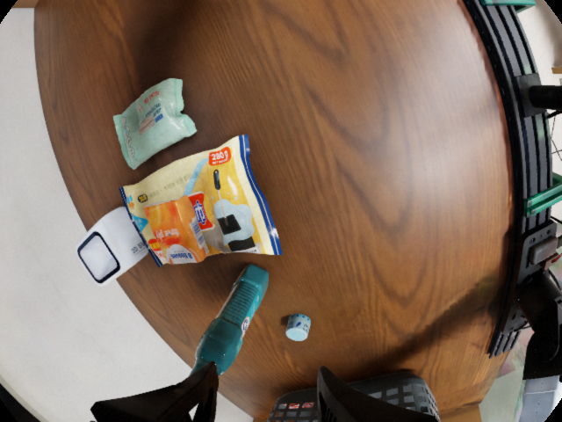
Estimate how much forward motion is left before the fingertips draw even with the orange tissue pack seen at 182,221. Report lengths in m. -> The remaining forward travel before the fingers are even with the orange tissue pack seen at 182,221 is 0.112 m.
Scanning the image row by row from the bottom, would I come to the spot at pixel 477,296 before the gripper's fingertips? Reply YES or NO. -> NO.
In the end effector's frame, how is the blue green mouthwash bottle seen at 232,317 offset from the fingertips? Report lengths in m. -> The fingertips will meet the blue green mouthwash bottle seen at 232,317 after a gripper-frame move of 0.043 m left, 0.021 m down and 0.108 m forward.
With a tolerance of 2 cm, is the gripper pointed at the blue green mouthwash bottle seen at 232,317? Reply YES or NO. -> NO
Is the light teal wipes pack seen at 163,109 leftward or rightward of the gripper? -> With the gripper as reference, the light teal wipes pack seen at 163,109 sits to the left.
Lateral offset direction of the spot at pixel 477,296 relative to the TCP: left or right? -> Measured against the claw, the spot at pixel 477,296 lies right.
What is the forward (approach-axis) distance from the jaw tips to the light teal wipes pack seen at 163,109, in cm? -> Measured along the approach axis, the fingertips are short of the light teal wipes pack seen at 163,109 by 10.9 cm.
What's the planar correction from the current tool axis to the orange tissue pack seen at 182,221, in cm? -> To line the gripper up with the orange tissue pack seen at 182,221 in its own frame, it should move 9.2 cm left and 7.7 cm up.
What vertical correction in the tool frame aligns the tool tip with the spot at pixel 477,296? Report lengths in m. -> The up/down offset of the spot at pixel 477,296 from the tool axis, in gripper coordinates, is 0.039 m down.
